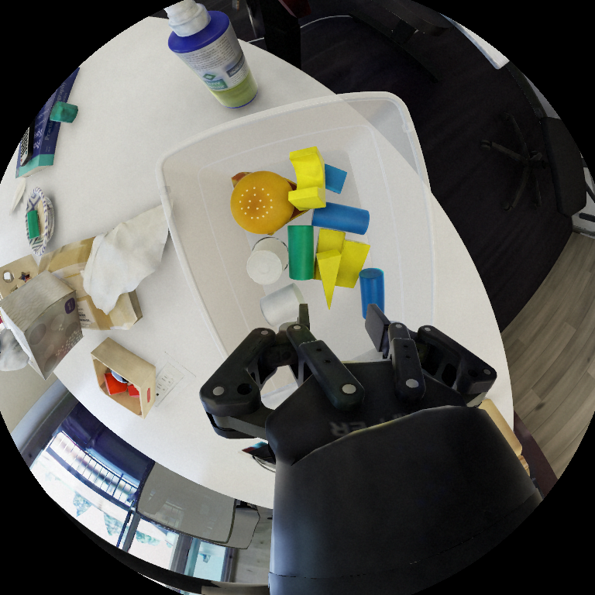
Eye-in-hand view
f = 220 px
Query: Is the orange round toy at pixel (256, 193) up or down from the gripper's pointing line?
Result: To aim directly at the orange round toy at pixel (256, 193), the end effector must shift, in its own frame, up.
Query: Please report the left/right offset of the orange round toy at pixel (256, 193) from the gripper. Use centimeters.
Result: Approximately 7.4cm to the left.
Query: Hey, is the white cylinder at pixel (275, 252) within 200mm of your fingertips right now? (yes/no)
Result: Yes
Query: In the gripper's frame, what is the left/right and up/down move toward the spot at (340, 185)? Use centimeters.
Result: The in-plane displacement from the gripper axis to the spot at (340, 185) amounts to 1.6cm to the right and 11.0cm up.
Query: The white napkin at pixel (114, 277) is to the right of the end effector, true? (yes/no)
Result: No
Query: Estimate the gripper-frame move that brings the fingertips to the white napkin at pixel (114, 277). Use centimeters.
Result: The gripper should go 27.8cm to the left, 1.8cm up and 6.1cm forward.
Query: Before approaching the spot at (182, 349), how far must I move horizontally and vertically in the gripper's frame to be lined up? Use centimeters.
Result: In the end effector's frame, pointing the fingers straight at the spot at (182, 349) calls for a shift of 22.7cm to the left and 12.8cm down.
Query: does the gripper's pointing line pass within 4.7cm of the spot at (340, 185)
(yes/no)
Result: No
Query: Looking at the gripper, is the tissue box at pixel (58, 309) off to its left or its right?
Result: The tissue box at pixel (58, 309)? left.
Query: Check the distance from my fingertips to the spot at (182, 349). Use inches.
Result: It's 11.3in.
